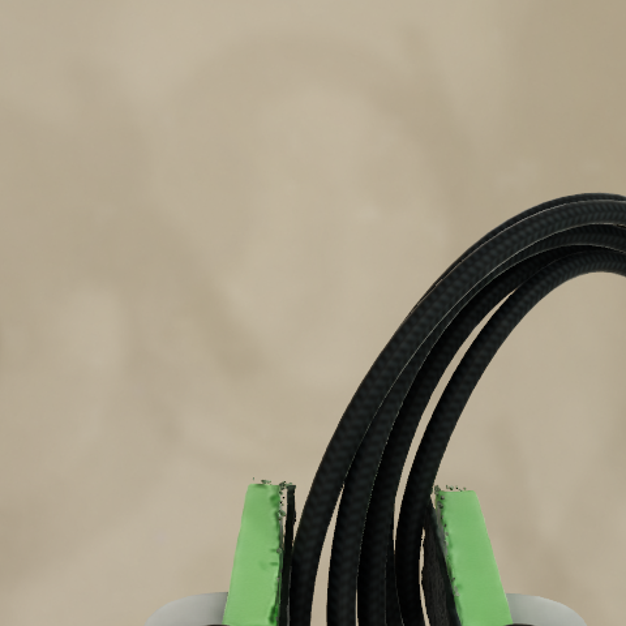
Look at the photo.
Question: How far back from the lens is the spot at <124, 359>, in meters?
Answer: Somewhere near 0.257 meters.

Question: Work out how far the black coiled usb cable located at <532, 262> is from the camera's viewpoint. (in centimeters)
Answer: I'd estimate 15.8 centimeters.

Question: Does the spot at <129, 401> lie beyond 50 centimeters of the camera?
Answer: no

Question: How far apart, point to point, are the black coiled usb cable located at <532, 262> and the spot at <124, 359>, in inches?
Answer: Somewhere around 5.7 inches.

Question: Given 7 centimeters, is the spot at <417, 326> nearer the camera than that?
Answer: no

